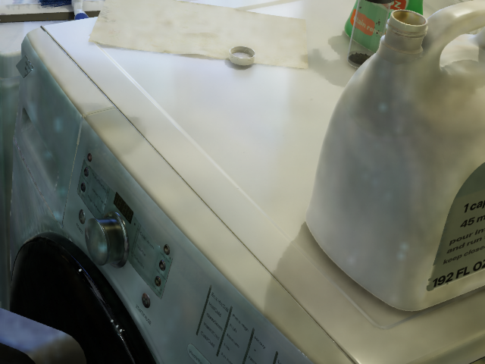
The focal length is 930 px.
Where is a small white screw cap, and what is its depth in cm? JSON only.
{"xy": [243, 54], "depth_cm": 119.3}
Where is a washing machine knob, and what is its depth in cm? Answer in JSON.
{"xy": [106, 240], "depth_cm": 96.3}
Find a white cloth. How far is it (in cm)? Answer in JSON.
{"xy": [198, 21], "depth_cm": 126.2}
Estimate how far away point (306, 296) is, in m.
0.836
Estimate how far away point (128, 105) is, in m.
1.065
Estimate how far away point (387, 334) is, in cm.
80.7
